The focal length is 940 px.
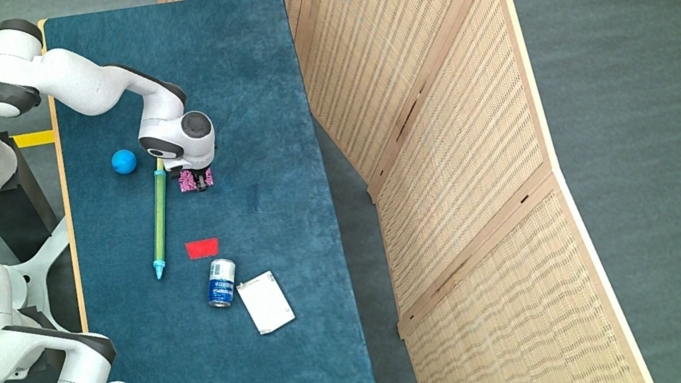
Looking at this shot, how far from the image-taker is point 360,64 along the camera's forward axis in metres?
2.851

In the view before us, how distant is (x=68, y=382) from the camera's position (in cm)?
193.3

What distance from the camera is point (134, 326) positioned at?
2.463 meters

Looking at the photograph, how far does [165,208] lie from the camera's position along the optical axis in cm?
257.6

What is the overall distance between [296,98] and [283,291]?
22.62 inches

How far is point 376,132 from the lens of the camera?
120.35 inches

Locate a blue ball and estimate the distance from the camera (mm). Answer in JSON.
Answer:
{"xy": [125, 159], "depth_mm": 2540}

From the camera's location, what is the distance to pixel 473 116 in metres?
2.203

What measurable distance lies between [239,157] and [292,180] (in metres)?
0.164

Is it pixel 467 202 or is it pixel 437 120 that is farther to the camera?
pixel 437 120

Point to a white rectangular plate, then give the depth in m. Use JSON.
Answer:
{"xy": [260, 294], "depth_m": 2.524}

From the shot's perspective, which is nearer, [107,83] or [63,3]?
[107,83]

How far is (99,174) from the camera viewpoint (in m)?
2.584

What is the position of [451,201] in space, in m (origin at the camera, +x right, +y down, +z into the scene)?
(0.293, 0.025, 2.466)

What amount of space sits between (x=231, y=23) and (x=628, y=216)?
1718 millimetres

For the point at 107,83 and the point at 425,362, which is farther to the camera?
the point at 425,362

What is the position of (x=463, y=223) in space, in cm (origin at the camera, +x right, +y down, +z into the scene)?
(31.4, 8.2, 239.6)

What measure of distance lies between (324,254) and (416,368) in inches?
31.02

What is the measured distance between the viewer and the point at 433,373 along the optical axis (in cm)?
299.0
